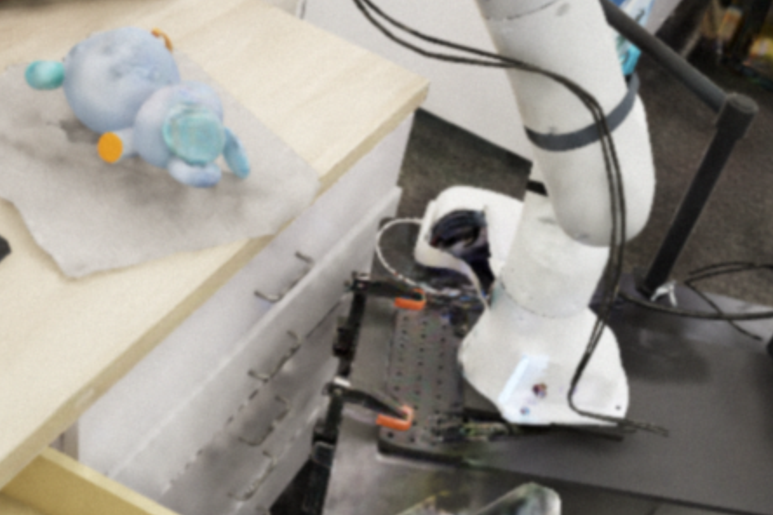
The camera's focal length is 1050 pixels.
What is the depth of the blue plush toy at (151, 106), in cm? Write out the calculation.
Real size ≈ 13.4 cm
Endpoints: (101, 158), (180, 78)
Size in the image = √((180 - 101)² + (158 - 78)²) = 112 px
Depth = focal length × real size / size in the image = 1050 × 13.4 / 112 = 125.6 cm
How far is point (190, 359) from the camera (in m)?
1.257
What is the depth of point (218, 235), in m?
1.231
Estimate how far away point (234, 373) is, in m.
1.394
